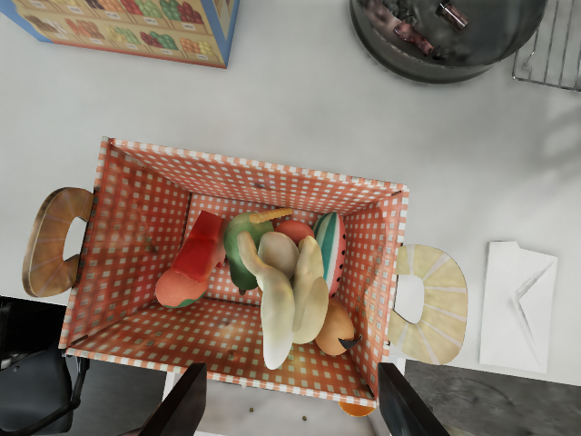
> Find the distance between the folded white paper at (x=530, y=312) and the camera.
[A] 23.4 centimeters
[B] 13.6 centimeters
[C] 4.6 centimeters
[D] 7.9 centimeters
A
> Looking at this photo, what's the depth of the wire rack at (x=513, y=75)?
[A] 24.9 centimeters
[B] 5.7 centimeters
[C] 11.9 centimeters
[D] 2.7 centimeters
A
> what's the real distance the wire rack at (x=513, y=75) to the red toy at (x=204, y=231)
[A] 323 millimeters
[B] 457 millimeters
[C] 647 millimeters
B
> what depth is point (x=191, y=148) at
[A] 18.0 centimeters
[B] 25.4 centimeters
B
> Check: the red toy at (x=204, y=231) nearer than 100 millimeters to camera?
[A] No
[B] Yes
A
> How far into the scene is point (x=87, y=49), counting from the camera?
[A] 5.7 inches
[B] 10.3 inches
B
